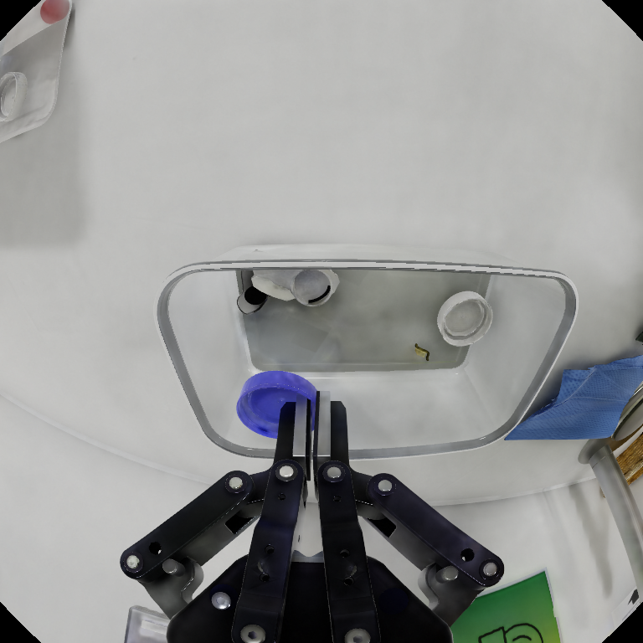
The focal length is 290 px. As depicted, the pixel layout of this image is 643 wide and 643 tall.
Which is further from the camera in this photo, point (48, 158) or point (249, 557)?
point (48, 158)

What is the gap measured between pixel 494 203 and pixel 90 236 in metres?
0.219

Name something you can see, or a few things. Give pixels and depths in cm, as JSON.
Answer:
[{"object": "white cap", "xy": [466, 321], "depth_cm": 15.3}, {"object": "blue cloth", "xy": [599, 392], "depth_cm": 19.3}]

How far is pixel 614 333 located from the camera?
0.164m

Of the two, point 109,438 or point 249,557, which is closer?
point 249,557

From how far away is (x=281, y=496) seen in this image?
0.281 ft

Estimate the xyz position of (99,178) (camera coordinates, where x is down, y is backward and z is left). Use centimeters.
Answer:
(-7.5, -11.0, 11.7)

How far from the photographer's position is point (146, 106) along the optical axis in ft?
0.306

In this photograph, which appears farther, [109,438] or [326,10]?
[109,438]

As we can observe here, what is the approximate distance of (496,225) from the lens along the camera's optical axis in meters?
0.126

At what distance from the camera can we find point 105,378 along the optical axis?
19.2 centimetres

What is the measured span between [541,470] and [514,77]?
45.2 centimetres

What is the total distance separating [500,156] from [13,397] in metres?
0.549

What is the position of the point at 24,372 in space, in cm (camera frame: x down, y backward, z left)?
(5.6, -19.9, 32.3)

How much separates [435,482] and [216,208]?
1.087ft

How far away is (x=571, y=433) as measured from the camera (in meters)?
0.230

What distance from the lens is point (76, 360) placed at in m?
0.182

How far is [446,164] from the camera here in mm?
111
